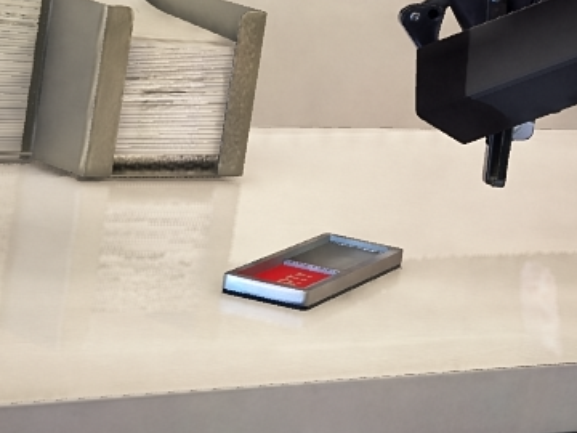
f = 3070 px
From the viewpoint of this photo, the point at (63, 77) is 195 cm away.
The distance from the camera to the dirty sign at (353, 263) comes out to 177 cm.
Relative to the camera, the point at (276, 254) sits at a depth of 174 cm.
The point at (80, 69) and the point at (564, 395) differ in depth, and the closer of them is the point at (564, 395).
